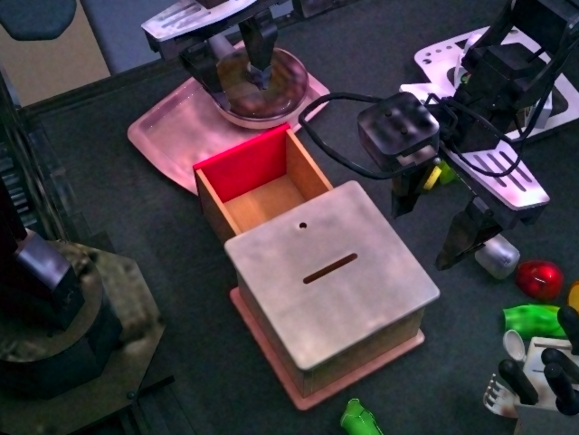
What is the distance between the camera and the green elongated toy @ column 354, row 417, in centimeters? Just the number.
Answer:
74.9
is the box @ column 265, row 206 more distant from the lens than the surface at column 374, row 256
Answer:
yes
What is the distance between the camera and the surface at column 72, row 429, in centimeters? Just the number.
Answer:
74.4
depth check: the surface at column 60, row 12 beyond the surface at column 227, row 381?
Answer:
yes
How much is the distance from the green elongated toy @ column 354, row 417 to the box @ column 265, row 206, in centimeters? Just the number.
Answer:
26.4
